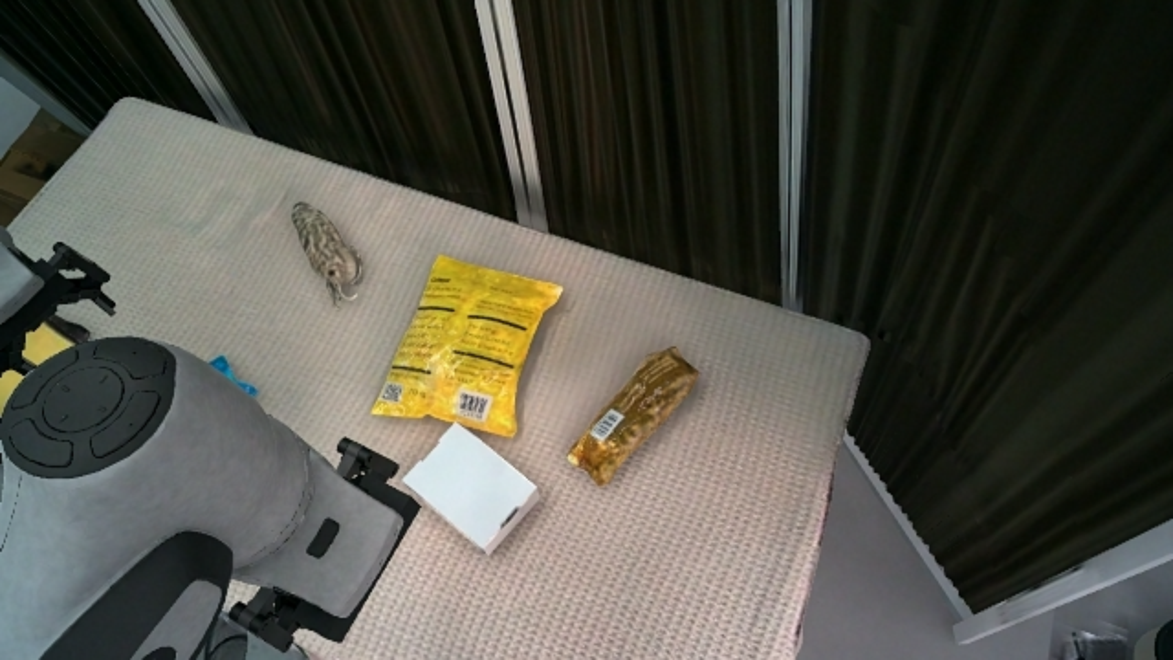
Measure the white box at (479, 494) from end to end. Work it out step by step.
Real size ≈ 13.0 cm
Endpoints: (430, 453), (515, 524)
Size in pixels = √((515 - 430)² + (524 - 453)²) = 111 px
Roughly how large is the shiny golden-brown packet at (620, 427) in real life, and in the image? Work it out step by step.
Real size ≈ 18.3 cm
Endpoints: (583, 470), (682, 357)
Size in pixels = √((682 - 583)² + (470 - 357)²) = 150 px
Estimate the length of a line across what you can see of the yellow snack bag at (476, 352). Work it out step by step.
Real size ≈ 15.8 cm
Endpoints: (406, 330), (521, 367)
Size in pixels = √((521 - 406)² + (367 - 330)²) = 121 px
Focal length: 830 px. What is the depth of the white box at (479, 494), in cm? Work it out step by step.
Distance from the camera = focal length · real size / size in pixels = 830 · 13.0 / 111 = 97.2 cm
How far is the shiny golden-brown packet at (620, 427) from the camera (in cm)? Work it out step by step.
Distance from the camera = focal length · real size / size in pixels = 830 · 18.3 / 150 = 101.3 cm
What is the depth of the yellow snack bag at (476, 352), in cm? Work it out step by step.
Distance from the camera = focal length · real size / size in pixels = 830 · 15.8 / 121 = 108.4 cm
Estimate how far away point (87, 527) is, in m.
0.34
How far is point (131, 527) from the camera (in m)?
0.35
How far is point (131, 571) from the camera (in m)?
0.35
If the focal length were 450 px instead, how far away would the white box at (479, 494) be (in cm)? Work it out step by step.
Distance from the camera = focal length · real size / size in pixels = 450 · 13.0 / 111 = 52.7 cm
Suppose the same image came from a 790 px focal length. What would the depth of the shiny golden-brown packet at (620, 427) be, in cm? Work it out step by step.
Distance from the camera = focal length · real size / size in pixels = 790 · 18.3 / 150 = 96.4 cm
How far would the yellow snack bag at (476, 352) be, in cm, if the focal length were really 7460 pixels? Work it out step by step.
Distance from the camera = focal length · real size / size in pixels = 7460 · 15.8 / 121 = 974.1 cm
